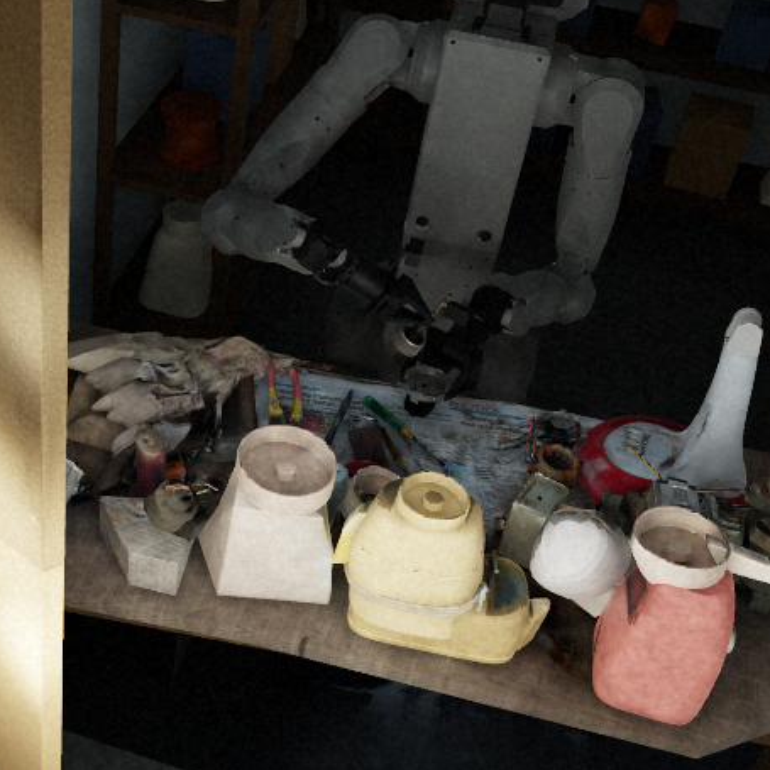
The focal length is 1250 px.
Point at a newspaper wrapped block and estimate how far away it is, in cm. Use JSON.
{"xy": [124, 527], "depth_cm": 171.4}
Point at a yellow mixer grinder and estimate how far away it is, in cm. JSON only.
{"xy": [444, 584], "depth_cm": 157.7}
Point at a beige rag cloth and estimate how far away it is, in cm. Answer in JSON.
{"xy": [137, 374], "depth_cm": 193.4}
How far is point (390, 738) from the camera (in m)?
2.411
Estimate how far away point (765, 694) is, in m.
1.661
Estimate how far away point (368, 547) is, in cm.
158.0
